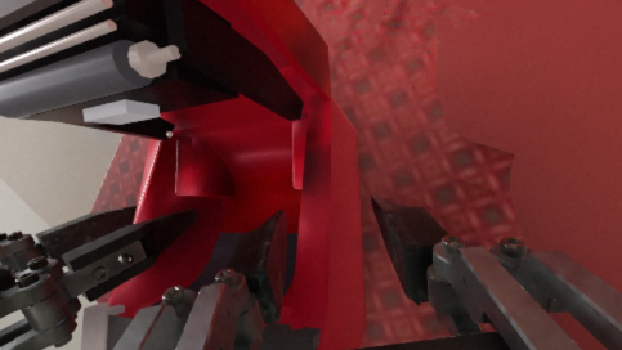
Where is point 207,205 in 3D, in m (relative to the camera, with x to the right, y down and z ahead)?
(-0.074, 0.022, 0.192)

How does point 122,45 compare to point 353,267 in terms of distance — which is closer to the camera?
point 122,45

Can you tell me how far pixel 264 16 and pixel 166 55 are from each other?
0.026 m

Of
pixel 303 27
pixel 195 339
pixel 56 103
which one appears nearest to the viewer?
pixel 195 339

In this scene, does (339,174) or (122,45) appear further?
(339,174)

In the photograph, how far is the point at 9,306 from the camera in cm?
8.3

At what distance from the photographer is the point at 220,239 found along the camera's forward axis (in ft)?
0.558

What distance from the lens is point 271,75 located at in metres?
0.102

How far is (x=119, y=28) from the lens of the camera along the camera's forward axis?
0.061 m

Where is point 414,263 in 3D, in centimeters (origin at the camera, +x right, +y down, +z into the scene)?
(3.1, 2.6, 8.1)

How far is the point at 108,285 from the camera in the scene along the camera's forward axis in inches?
4.48

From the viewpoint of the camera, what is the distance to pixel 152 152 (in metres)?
0.161

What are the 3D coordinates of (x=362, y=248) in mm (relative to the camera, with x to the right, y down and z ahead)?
(34, 49, 180)

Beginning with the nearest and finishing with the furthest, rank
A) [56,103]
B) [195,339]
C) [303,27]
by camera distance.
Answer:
[195,339]
[56,103]
[303,27]

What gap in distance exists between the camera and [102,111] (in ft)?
0.281

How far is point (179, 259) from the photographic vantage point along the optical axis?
0.165 metres

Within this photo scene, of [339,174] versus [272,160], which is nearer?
[339,174]

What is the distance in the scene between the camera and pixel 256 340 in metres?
0.078

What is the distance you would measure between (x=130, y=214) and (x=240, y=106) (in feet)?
0.332

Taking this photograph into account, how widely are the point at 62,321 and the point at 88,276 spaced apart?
0.73 inches

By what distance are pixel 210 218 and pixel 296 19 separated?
0.486 ft

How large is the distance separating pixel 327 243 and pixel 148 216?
0.103 metres

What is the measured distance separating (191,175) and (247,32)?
0.095 m
